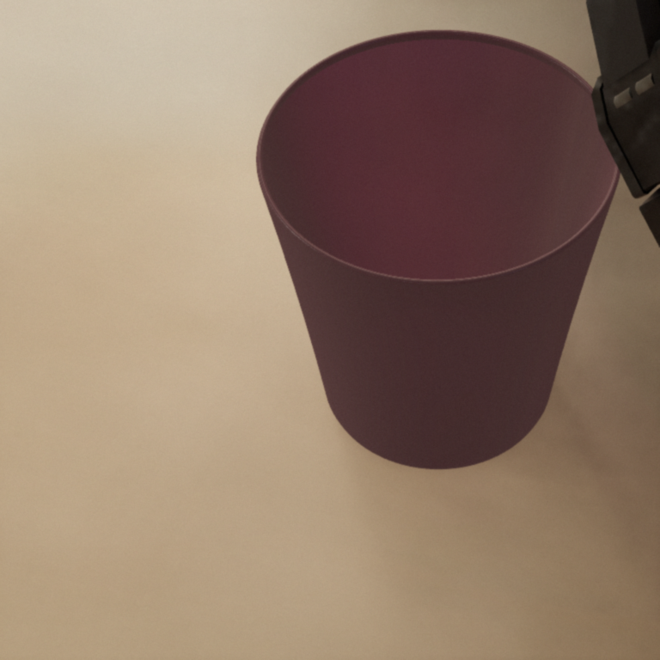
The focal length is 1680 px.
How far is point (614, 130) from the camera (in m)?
0.30
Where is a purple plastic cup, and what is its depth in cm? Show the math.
Position in the image: (460, 221)
Endpoints: (394, 34), (521, 438)
Apparent span = √((521 - 394)² + (438 - 34)²) = 423 px
Real span ≈ 10.2 cm
Depth = focal length · real span / apparent span = 1680 · 10.2 / 423 = 40.5 cm
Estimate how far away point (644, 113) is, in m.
0.30
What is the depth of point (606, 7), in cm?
30.2
